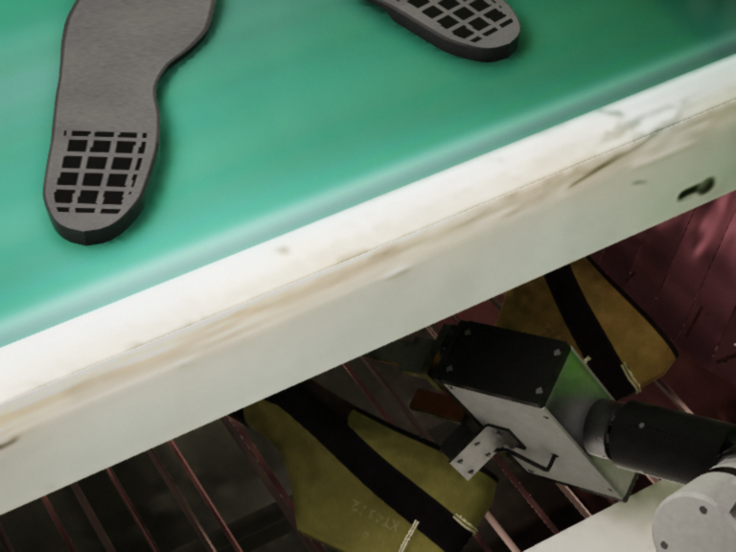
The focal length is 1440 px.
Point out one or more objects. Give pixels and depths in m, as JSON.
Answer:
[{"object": "dark grey shoe sole", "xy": [116, 91], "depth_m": 0.842}]

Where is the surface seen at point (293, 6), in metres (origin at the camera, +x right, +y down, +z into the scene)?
(-0.047, -0.171, 0.913)

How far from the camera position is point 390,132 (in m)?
0.83

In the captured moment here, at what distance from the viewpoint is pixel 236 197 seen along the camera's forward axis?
2.604 ft

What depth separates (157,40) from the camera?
880 mm

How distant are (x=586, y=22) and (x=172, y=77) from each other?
0.853ft

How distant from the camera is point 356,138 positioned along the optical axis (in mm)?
827

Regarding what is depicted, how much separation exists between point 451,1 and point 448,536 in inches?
14.97

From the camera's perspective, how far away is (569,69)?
87.0 cm

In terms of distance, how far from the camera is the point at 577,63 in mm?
874

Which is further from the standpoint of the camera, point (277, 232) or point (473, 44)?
point (473, 44)

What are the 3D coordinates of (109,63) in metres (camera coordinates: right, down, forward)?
(-0.155, -0.127, 0.864)

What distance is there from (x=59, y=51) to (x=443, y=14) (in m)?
0.24

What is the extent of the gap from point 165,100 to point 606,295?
440 millimetres

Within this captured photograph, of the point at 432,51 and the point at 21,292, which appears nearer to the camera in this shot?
the point at 21,292

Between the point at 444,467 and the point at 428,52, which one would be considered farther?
the point at 444,467

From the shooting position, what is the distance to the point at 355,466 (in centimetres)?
104.2

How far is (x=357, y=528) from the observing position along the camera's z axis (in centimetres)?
104.5
